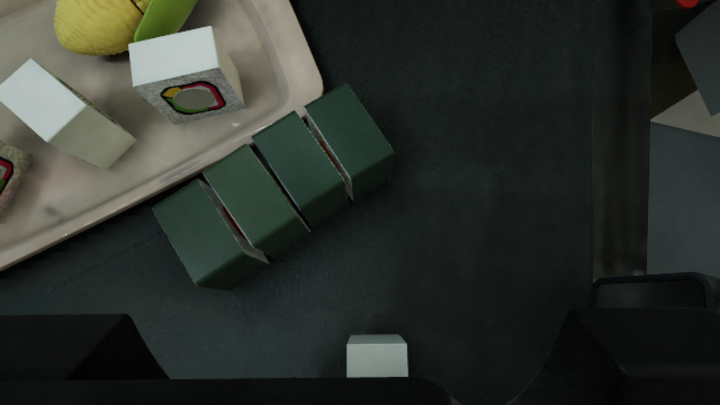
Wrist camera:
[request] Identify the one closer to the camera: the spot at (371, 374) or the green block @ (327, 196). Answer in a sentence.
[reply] That would be the spot at (371, 374).
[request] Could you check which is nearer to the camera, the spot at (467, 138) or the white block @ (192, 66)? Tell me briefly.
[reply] The white block @ (192, 66), it seems.
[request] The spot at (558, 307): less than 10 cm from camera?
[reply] no
